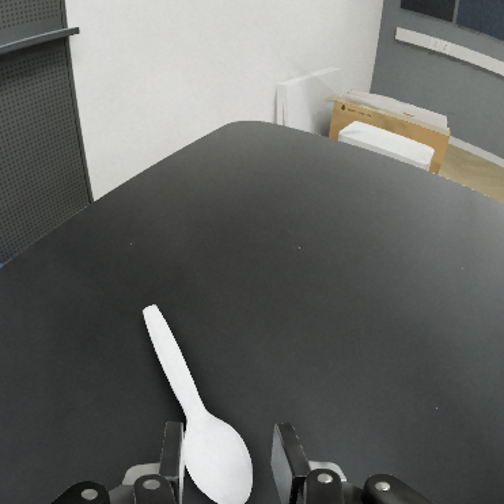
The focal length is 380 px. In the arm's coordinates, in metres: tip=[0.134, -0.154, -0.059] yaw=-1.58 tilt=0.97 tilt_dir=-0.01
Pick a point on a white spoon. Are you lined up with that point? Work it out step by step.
White spoon: at (231, 485)
Where the gripper would land, going straight down: (224, 470)
Gap right in the picture ≈ 0.003 m
Gap up in the picture ≈ -0.009 m
Picture right, in the arm's axes = (cos(yaw), sin(yaw)) = (cos(-1.58), sin(-1.58)) = (-0.009, -1.000)
Picture up, in the arm's axes = (-sin(yaw), cos(yaw)) = (1.000, -0.009)
Move = gap right · picture right + gap up · picture up = 0.003 · (-0.009, -1.000) + (-0.009) · (1.000, -0.009) = (-0.009, -0.003) m
Goal = tip + move = (0.134, -0.154) + (-0.009, -0.003) = (0.125, -0.157) m
Distance to move = √((-0.009)² + (-0.003)²) = 0.009 m
Lined up (within 0.02 m)? 0.009 < 0.02, so yes
